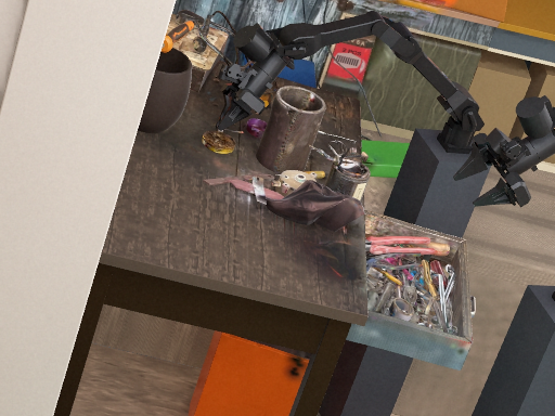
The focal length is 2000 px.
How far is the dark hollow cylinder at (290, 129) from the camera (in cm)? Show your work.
Real size ≈ 10.7 cm
Opposite edges: (267, 122), (315, 138)
Apparent size = √((315 − 267)² + (138 − 122)²) = 51 px
Distance from the camera = focal length × real size ÷ apparent size = 2000 × 10.7 ÷ 51 = 419.6 cm
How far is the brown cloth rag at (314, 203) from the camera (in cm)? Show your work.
Real size ≈ 8.9 cm
Opposite edges: (308, 225), (321, 184)
Apparent size = √((321 − 308)² + (225 − 184)²) = 43 px
Distance from the camera = focal length × real size ÷ apparent size = 2000 × 8.9 ÷ 43 = 414.0 cm
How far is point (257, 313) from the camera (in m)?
3.93
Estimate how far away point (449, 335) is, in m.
4.03
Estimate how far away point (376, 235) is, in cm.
433.2
